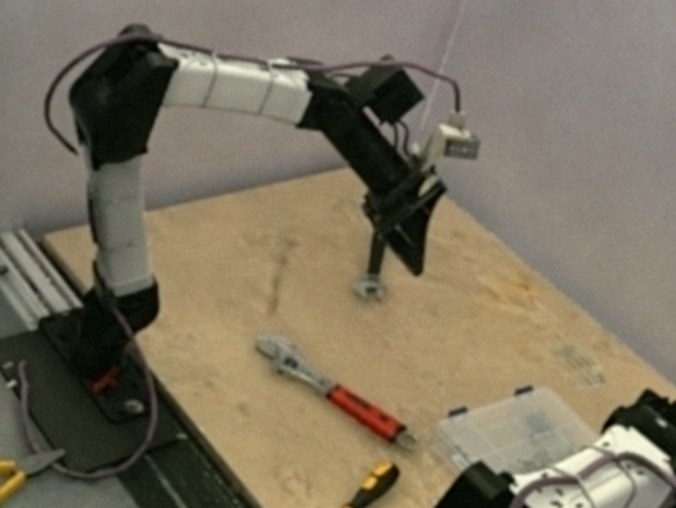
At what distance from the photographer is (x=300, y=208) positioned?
6.154ft

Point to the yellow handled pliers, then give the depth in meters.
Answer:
(43, 459), 1.316 meters

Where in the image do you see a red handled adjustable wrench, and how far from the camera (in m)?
[346,397], 1.520 m

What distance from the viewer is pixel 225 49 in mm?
1687

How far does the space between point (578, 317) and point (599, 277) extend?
7.4 cm

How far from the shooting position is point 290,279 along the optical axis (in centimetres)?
172.1

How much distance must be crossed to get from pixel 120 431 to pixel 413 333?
48.4cm

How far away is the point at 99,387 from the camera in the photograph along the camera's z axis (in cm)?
141.9

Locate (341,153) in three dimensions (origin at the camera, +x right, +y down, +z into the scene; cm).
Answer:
(0.4, -12.0, 139.9)

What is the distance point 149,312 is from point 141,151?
238 mm

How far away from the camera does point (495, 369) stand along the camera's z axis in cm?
168.1

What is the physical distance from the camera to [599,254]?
1.852 metres

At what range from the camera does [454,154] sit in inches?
54.72

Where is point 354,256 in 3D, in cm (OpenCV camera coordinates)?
(2.4, 0.3, 181.0)

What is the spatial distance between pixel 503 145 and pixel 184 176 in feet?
1.752

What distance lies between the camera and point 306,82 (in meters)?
1.293
